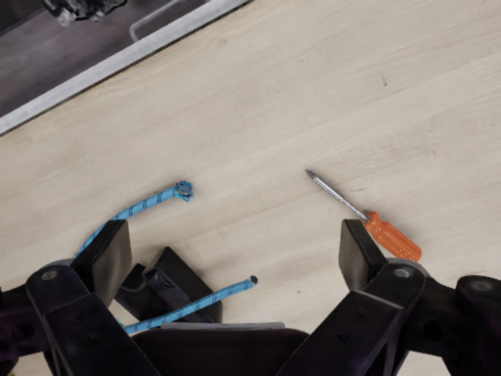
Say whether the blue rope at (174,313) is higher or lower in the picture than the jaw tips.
In the picture, the blue rope at (174,313) appears lower than the jaw tips.
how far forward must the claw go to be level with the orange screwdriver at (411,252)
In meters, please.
Around 0.261m to go.
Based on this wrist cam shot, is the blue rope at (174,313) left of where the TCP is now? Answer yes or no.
yes
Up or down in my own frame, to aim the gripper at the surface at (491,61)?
In the gripper's own frame, pointing straight at the surface at (491,61) requires the gripper to move up.
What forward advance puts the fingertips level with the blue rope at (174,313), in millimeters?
Roughly 261mm.
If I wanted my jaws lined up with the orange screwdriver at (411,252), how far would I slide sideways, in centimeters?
For the orange screwdriver at (411,252): 21.3cm right.
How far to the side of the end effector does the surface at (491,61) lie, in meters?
0.259m right to line up with the surface at (491,61).
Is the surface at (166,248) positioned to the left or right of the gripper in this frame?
Should be left.
